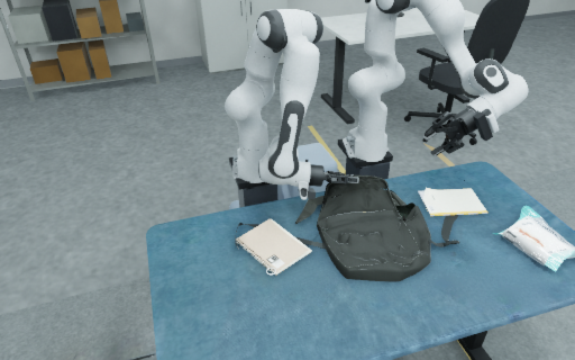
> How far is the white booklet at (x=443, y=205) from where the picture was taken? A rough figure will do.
1.6 m
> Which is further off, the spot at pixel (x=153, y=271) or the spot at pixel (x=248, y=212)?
the spot at pixel (x=248, y=212)
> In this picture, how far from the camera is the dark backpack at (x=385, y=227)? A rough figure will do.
1.5 m
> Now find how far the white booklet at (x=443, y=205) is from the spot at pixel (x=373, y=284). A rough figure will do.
0.5 m
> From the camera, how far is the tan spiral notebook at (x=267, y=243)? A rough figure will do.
1.4 m
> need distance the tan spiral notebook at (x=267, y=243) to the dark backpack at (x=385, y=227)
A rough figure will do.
0.4 m
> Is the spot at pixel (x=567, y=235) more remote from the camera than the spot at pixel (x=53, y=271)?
no
